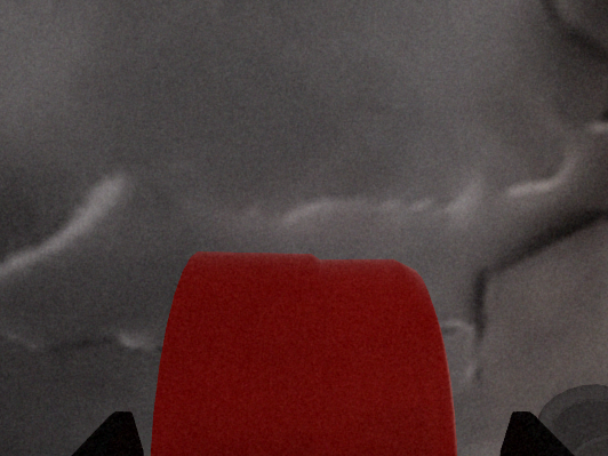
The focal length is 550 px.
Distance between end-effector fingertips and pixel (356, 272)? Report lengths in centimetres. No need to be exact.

about 3 cm

